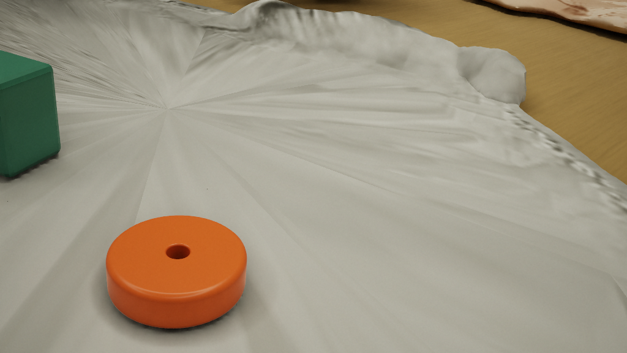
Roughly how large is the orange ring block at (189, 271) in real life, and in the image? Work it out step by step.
Actual size ≈ 3.4 cm
Endpoints: (106, 271), (245, 271)
Apparent size = 245 - 106 = 139 px
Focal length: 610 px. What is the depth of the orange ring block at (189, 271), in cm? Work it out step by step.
Depth = focal length × actual size / apparent size = 610 × 3.4 / 139 = 14.9 cm
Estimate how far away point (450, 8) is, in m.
0.49
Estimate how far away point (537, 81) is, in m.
0.36
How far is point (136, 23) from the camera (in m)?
0.36
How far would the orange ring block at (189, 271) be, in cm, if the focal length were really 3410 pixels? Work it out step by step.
Depth = focal length × actual size / apparent size = 3410 × 3.4 / 139 = 83.4 cm
